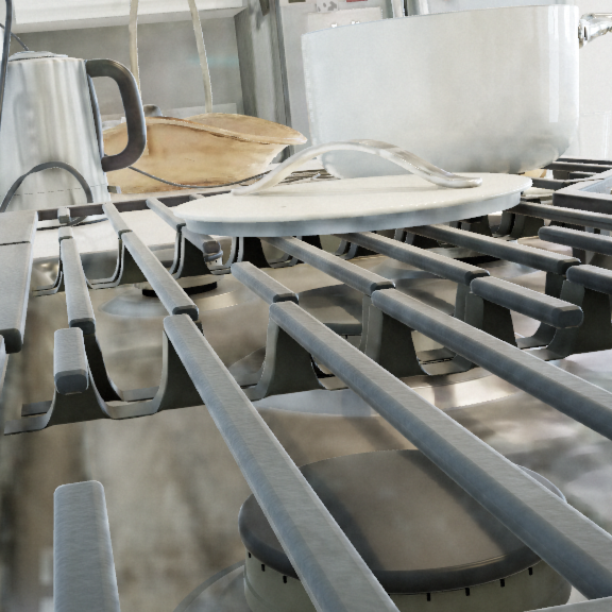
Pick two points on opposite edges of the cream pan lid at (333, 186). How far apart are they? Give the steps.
Physical size ≈ 18.6 cm
Opposite edges: (197, 198), (504, 173)
Size in pixels = √((504 − 197)² + (198 − 173)²) = 308 px
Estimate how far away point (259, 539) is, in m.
0.234
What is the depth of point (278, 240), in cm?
50.8
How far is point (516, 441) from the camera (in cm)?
38.0
